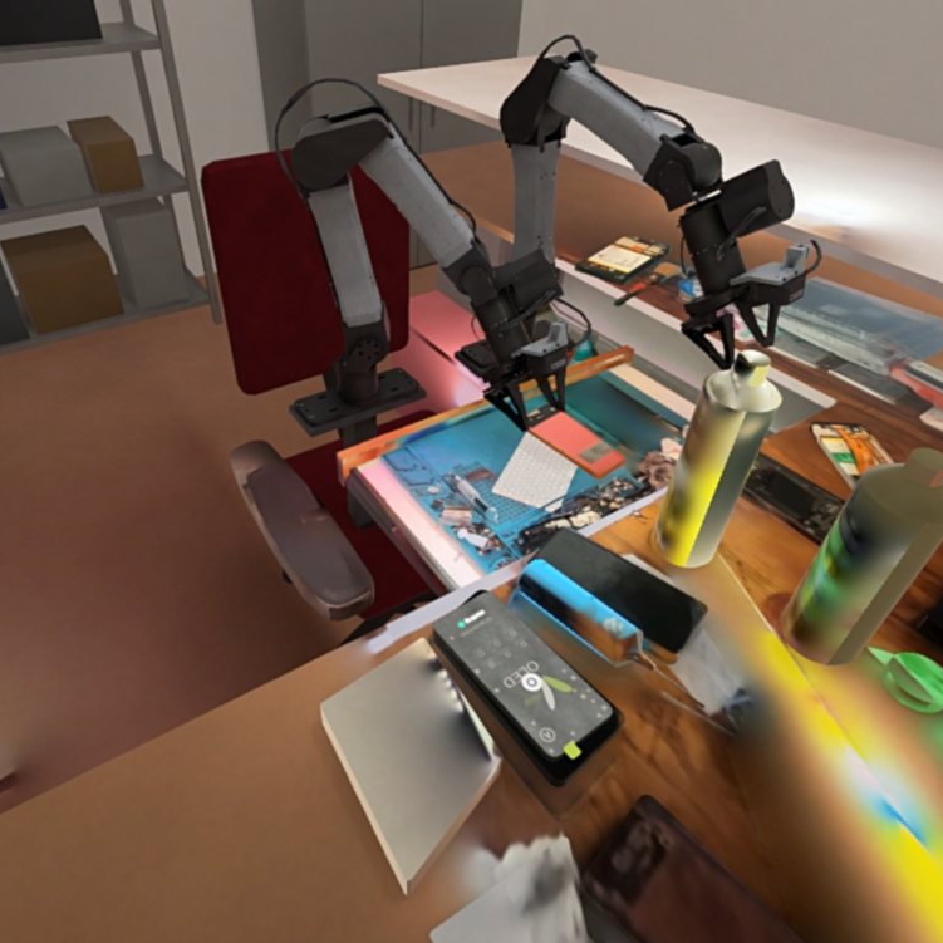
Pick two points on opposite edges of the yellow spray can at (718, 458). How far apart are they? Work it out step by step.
Actual size ≈ 6.4 cm
Opposite edges: (683, 443), (749, 472)
Apparent size = √((749 − 683)² + (472 − 443)²) = 72 px
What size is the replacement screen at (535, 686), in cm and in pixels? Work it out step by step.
Actual size ≈ 16.1 cm
Opposite edges: (457, 607), (584, 735)
Apparent size = √((584 − 457)² + (735 − 607)²) = 180 px
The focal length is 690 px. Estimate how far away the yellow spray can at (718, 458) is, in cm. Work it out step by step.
Depth = focal length × actual size ÷ apparent size = 690 × 6.4 ÷ 72 = 61.3 cm
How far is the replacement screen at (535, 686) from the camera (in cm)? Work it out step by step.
Depth = focal length × actual size ÷ apparent size = 690 × 16.1 ÷ 180 = 61.7 cm
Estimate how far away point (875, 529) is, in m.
0.538
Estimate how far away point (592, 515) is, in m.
0.917
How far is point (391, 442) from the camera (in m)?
1.024
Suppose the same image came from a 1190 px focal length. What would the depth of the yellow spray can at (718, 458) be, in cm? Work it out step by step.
Depth = focal length × actual size ÷ apparent size = 1190 × 6.4 ÷ 72 = 105.8 cm
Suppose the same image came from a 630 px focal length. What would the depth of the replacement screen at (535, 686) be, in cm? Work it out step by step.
Depth = focal length × actual size ÷ apparent size = 630 × 16.1 ÷ 180 = 56.4 cm
